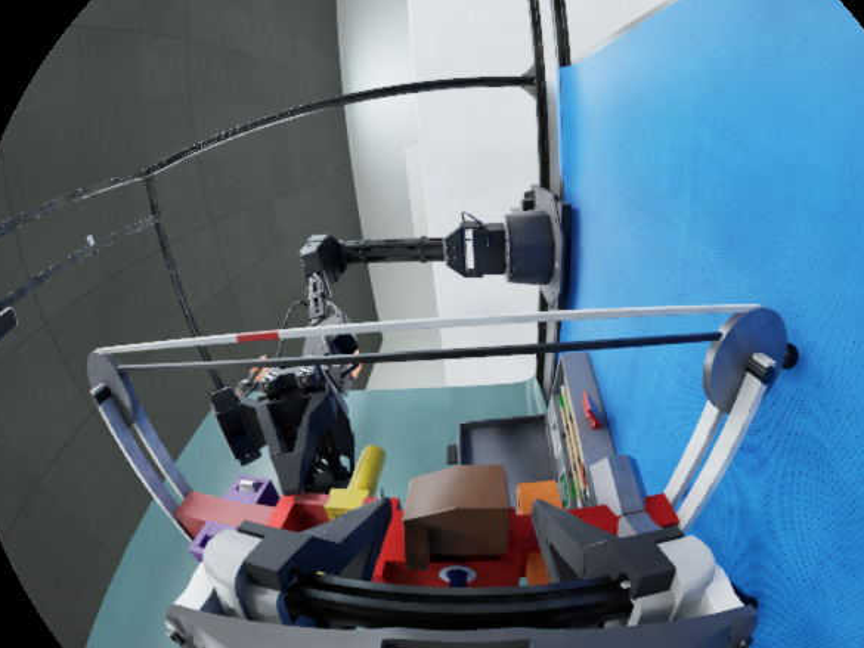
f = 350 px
What lateral correction lines the TCP up with point (687,78), in centimeters?
Right by 16 centimetres
Which is closer to the end-of-arm tool, point (595,478) or point (279,526)?
Point (595,478)
Should the arm shift up or down, in the image from its camera, to be aimed at point (687,78)?
Up
How far away does point (687,78) sit from the point where this was shot, in centimeters?
17 centimetres
